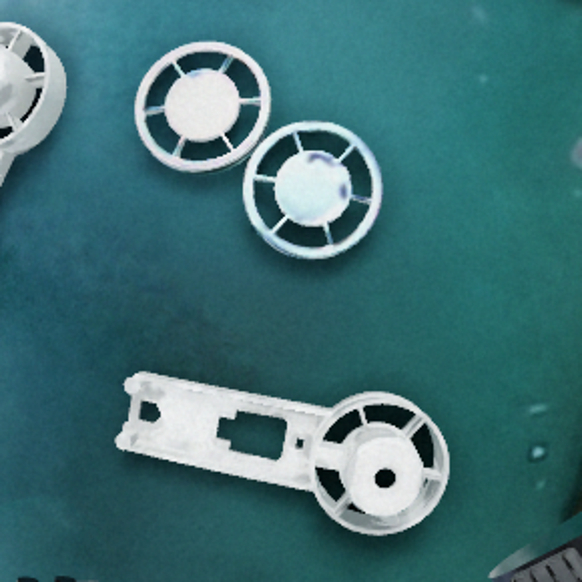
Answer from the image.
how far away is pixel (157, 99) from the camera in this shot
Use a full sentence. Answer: The camera sees pixel (157, 99) at a depth of 0.190 metres.
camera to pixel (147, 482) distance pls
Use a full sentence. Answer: The camera sees pixel (147, 482) at a depth of 0.188 metres.
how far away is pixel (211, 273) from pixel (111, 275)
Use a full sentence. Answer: A straight line from pixel (111, 275) to pixel (211, 273) would be 0.030 metres long.
